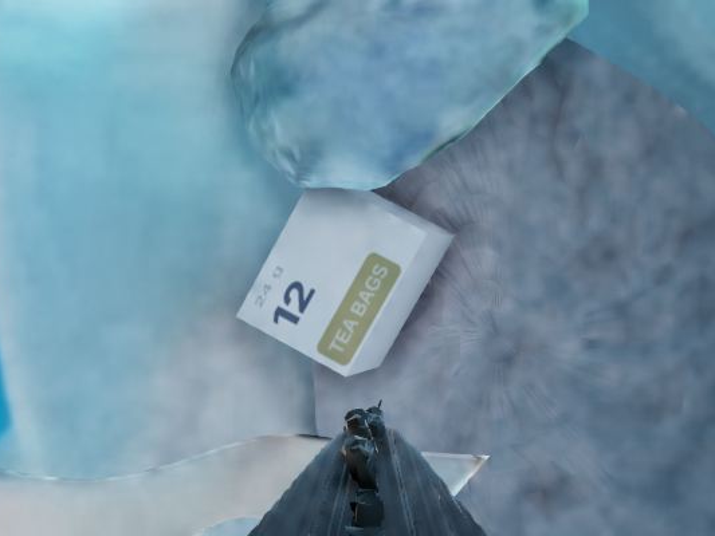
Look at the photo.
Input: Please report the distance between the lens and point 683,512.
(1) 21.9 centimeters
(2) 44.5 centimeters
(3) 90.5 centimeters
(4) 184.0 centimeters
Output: 1
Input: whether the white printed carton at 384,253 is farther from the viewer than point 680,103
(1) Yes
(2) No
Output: 2
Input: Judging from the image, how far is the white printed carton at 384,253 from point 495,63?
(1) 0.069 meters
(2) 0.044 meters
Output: 1
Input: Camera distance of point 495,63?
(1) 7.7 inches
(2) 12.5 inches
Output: 1
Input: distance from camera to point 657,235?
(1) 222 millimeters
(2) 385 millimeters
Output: 1
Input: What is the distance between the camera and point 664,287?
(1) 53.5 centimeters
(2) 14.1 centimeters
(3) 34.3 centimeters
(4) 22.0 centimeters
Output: 4
